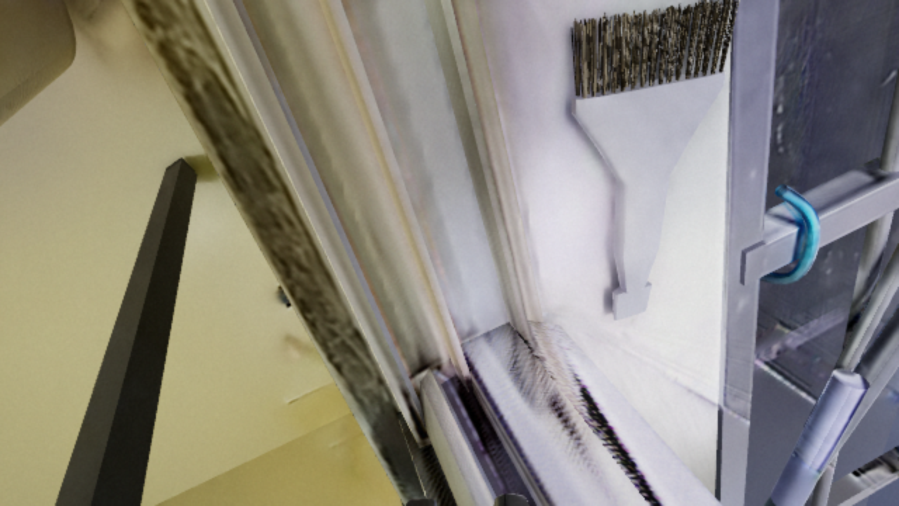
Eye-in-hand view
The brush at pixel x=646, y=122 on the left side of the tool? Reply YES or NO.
NO.
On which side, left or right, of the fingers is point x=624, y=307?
Right.
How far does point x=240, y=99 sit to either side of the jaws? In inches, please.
2.8 inches to the left.
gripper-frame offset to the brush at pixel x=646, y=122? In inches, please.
3.0 inches to the right, 1.3 inches up, 6.4 inches forward.
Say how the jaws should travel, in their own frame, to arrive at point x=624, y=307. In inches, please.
3.3 inches to the right, 2.5 inches down, 6.8 inches forward.
